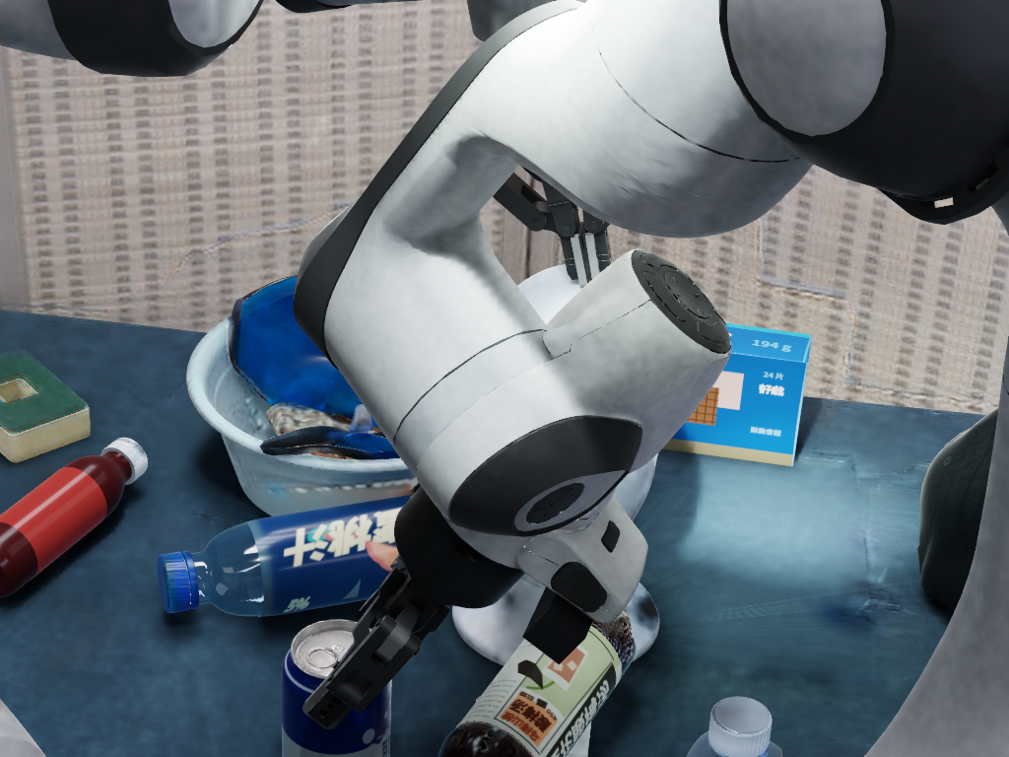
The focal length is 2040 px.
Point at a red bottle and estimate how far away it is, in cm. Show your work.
Location: (22, 526)
Edges: (40, 484), (82, 537)
Apparent size = sqrt((82 - 40)^2 + (537 - 484)^2) = 68 px
Real size: about 4.8 cm
Depth = focal length * real size / apparent size = 2040 * 4.8 / 68 = 144.0 cm
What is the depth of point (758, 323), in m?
1.84
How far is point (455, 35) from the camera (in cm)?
178.6
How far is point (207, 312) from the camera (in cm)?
184.2
